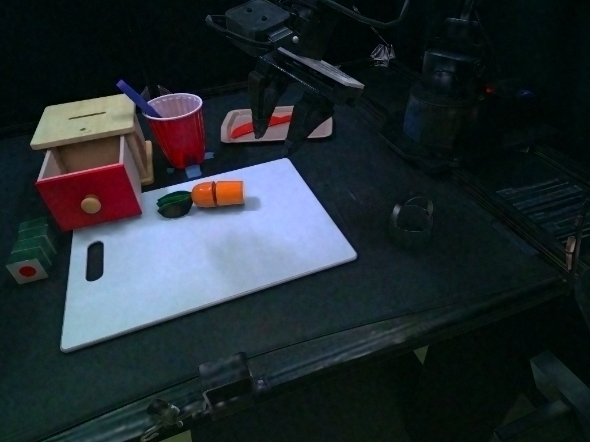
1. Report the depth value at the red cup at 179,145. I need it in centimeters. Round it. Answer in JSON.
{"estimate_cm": 67}
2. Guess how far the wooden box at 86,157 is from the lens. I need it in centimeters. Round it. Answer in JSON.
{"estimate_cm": 65}
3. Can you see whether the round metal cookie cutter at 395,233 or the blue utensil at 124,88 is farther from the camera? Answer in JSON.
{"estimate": "blue utensil"}
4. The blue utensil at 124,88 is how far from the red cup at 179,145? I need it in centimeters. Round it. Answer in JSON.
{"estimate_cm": 12}
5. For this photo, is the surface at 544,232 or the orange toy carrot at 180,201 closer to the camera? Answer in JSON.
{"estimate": "surface at 544,232"}
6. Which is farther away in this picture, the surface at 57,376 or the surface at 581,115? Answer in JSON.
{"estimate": "surface at 581,115"}
